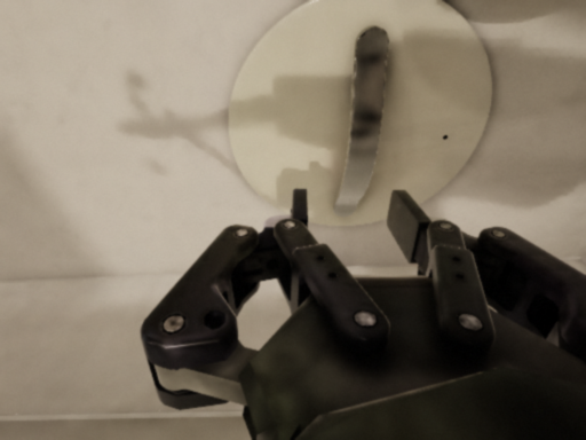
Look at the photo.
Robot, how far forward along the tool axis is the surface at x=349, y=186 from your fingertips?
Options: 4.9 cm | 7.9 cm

7.9 cm

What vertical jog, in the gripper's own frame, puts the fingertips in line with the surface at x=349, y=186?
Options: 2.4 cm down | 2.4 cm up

2.4 cm down

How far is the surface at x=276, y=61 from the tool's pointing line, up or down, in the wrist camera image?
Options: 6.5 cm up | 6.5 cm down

6.5 cm up

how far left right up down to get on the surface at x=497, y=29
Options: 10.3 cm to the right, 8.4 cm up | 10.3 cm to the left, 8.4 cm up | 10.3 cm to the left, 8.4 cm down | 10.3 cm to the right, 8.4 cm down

10.3 cm to the right, 8.4 cm up

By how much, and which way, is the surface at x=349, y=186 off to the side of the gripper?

1.6 cm to the right.

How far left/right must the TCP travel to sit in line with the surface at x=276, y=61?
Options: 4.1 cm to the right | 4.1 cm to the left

4.1 cm to the left

